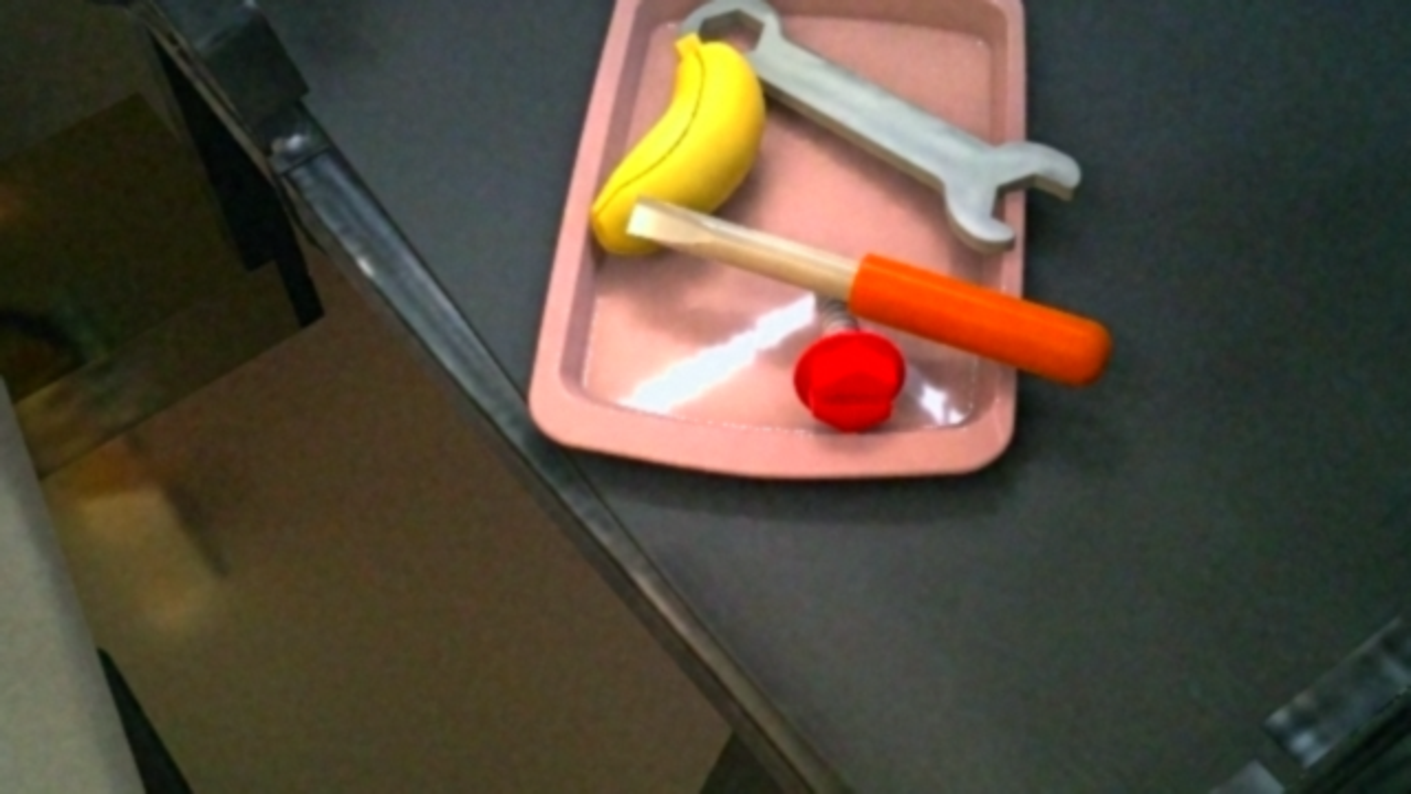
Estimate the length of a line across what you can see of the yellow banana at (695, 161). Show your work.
Actual size ≈ 3.5 cm
Edge pixels: (645, 136), (738, 183)
Size in the image = √((738 − 645)² + (183 − 136)²) = 104 px
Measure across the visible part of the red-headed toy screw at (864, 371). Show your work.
Actual size ≈ 3.3 cm
Edge pixels: (802, 356), (903, 381)
Size in the image = √((903 − 802)² + (381 − 356)²) = 104 px
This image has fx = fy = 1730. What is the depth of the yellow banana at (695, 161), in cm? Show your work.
Distance from the camera = focal length × actual size ÷ size in the image = 1730 × 3.5 ÷ 104 = 58.2 cm
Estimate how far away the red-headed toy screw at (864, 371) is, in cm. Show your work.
Distance from the camera = focal length × actual size ÷ size in the image = 1730 × 3.3 ÷ 104 = 54.9 cm
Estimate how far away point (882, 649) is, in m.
0.493
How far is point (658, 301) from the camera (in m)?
0.568
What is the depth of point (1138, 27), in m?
0.635
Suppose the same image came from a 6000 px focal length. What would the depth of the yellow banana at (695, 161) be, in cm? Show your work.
Distance from the camera = focal length × actual size ÷ size in the image = 6000 × 3.5 ÷ 104 = 201.9 cm
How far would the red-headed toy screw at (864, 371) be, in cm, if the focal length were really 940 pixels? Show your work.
Distance from the camera = focal length × actual size ÷ size in the image = 940 × 3.3 ÷ 104 = 29.8 cm
